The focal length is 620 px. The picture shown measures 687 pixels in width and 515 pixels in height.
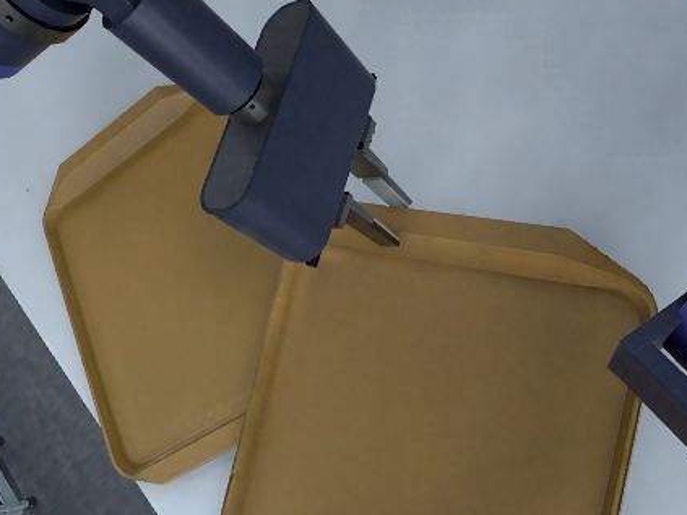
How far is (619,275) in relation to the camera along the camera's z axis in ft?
1.542

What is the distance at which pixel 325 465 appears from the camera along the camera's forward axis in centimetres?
54.0

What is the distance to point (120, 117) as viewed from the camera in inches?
30.16

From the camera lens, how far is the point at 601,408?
0.469 meters

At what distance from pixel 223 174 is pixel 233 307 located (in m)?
0.309

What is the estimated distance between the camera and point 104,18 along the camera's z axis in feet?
1.109

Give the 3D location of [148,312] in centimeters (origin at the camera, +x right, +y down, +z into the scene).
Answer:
(-23.3, 6.6, 72.5)

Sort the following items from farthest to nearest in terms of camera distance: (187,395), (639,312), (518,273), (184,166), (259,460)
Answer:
(184,166) → (187,395) → (259,460) → (518,273) → (639,312)

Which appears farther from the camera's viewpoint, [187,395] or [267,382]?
[187,395]

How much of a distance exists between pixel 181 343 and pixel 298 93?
392mm

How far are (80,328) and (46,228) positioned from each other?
15.4 centimetres

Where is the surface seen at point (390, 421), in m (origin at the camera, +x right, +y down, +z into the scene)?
(0.039, 0.139, 0.526)

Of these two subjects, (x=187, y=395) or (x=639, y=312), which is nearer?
(x=639, y=312)

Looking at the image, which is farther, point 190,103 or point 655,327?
point 190,103

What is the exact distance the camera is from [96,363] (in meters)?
0.738

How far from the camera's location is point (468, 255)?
0.515 metres

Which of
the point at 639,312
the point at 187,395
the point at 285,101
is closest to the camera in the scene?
the point at 285,101

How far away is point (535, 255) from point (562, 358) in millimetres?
82

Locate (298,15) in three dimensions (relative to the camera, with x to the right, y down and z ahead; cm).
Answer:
(-3.1, -16.1, 42.0)

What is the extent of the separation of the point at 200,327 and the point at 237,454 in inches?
7.05

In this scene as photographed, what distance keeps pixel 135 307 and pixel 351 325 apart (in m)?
0.313

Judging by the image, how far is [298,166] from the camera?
1.329 feet

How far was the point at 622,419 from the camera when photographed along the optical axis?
1.503ft
